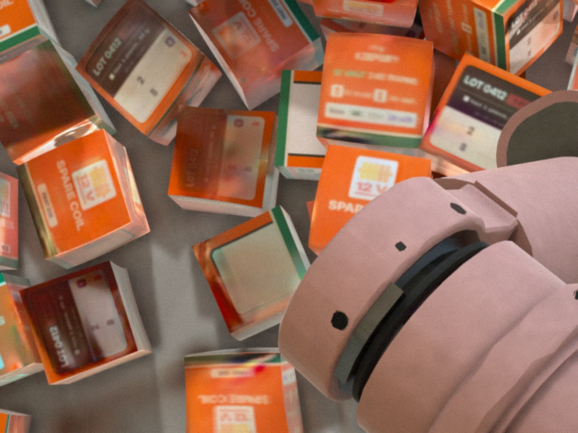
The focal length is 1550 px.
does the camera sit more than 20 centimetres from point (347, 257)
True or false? True.
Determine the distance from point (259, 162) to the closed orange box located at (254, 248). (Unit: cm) 4.3
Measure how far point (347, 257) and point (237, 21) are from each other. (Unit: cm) 44.1
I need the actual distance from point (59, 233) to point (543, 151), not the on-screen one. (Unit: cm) 33.9
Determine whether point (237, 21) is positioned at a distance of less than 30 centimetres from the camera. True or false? False.
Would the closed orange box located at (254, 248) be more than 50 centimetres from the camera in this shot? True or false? True.
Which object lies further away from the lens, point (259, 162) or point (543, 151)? point (259, 162)
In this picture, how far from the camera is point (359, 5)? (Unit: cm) 72.4
